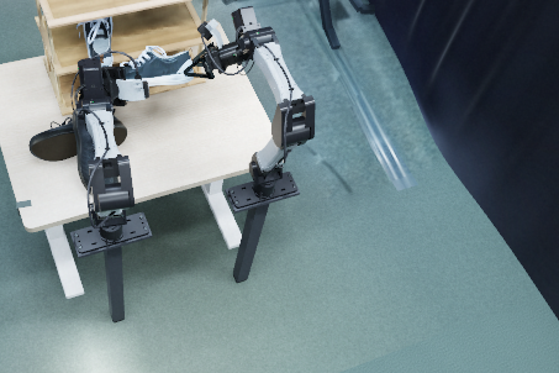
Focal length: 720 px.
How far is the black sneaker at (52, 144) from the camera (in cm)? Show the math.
Real size ≈ 9.9 cm
Edge pixels: (49, 129), (57, 161)
Size in pixels = sqrt((57 - 49)^2 + (161 - 129)^2) = 33 px
Depth = focal length * real size / size in pixels = 720 * 9.9 / 33 = 216.0 cm
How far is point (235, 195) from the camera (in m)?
2.10
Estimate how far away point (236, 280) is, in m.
2.63
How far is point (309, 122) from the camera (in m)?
1.76
